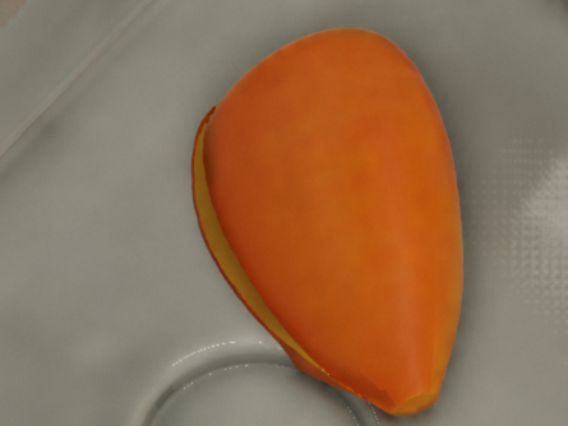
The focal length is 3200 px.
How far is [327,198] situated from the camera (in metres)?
0.522

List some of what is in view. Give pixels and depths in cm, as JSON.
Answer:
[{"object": "orange toy carrot", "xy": [333, 163], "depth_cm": 52.3}]

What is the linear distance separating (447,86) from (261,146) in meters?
0.040

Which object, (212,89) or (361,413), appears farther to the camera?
(212,89)

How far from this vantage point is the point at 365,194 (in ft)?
1.706

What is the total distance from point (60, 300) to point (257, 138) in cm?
4.2

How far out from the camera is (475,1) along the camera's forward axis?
0.563 metres

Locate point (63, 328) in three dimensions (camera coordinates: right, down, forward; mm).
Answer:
(-36, 19, 529)

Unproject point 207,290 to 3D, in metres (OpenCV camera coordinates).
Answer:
(-0.013, 0.013, 0.532)

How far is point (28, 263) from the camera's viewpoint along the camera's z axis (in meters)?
0.535

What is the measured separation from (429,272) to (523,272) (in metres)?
0.022

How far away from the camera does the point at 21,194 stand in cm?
54.3

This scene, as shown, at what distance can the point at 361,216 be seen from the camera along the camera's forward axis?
519 mm

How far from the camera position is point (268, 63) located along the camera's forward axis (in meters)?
0.538

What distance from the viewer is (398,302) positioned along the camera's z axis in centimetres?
51.5

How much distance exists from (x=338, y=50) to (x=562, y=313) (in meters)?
0.057
